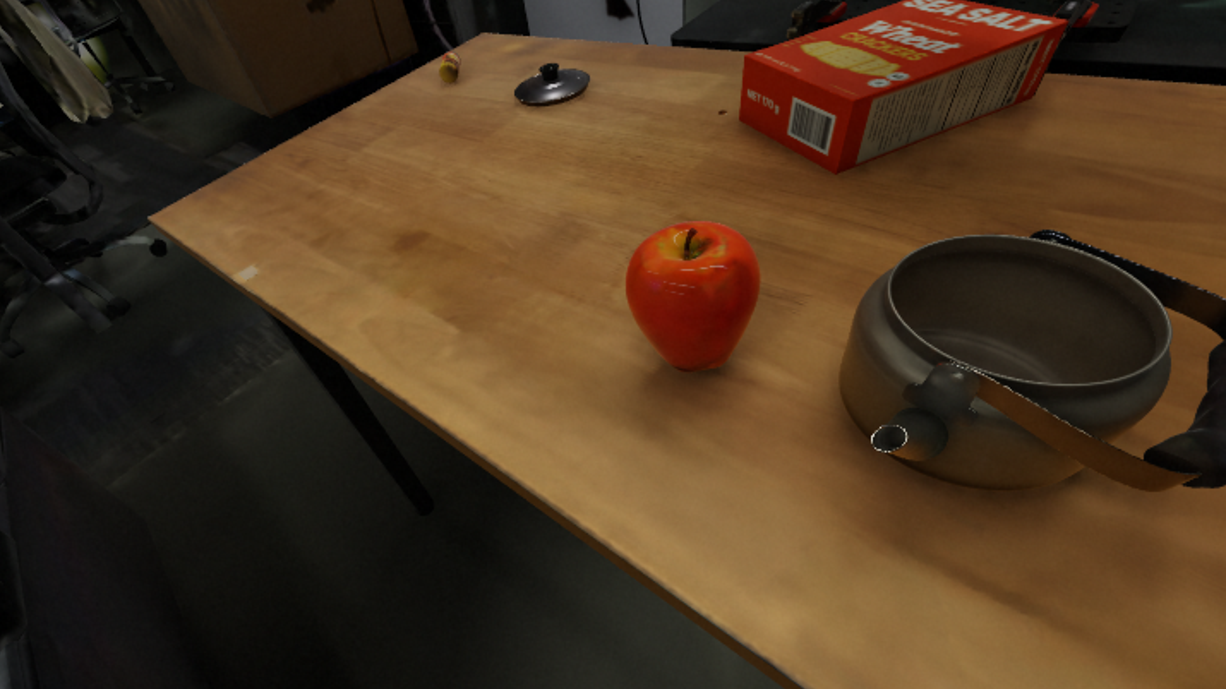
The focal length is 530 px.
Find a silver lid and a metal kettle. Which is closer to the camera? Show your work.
Silver lid: at (549, 88), depth ≈ 64.7 cm
Metal kettle: at (1084, 347), depth ≈ 26.4 cm
Depths: 26.4 < 64.7
Closer to the camera: metal kettle
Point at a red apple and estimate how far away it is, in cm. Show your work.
Position in the image: (697, 273)
Edges: (658, 353), (723, 224)
Size in pixels = √((723 - 658)² + (353 - 224)²) = 144 px
Physical size ≈ 7.9 cm
Distance from the camera = focal length · physical size / size in pixels = 530 · 7.9 / 144 = 29.1 cm
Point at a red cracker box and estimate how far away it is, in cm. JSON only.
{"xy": [919, 91], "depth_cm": 41.2}
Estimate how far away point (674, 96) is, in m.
0.595
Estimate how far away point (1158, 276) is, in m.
0.235
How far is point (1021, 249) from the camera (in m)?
0.258
